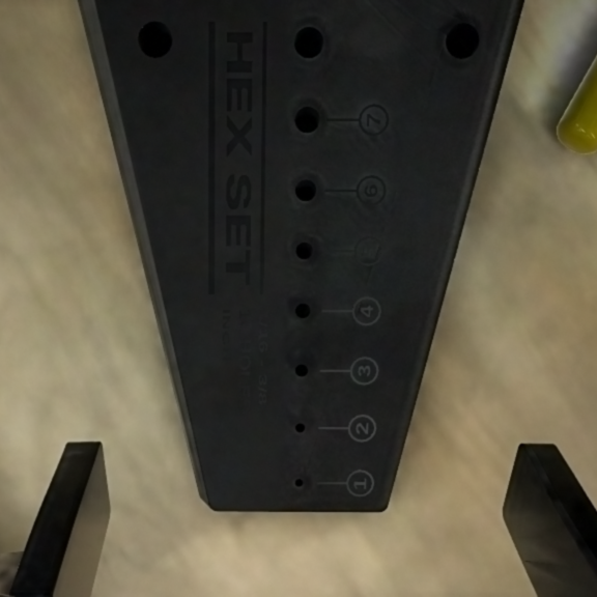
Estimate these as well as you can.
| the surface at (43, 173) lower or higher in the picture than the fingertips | higher |
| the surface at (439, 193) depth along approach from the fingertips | 4.3 cm |
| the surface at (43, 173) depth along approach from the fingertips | 7.6 cm |
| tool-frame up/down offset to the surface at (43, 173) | up by 3.9 cm |
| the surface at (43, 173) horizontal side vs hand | left |
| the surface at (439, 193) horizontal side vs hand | right |
